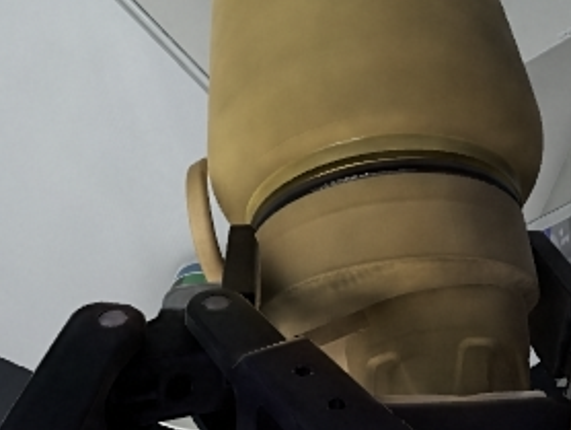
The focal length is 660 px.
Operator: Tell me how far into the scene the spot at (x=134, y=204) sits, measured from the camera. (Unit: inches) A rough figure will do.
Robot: ~19in
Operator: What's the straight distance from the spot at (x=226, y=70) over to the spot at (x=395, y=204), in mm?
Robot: ~59mm
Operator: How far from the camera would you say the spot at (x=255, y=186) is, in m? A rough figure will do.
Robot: ~0.15m
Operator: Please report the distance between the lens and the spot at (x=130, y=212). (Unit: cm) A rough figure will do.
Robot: ~48cm
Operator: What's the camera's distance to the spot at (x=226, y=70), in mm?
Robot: ~160mm
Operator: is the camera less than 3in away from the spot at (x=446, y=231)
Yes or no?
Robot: no
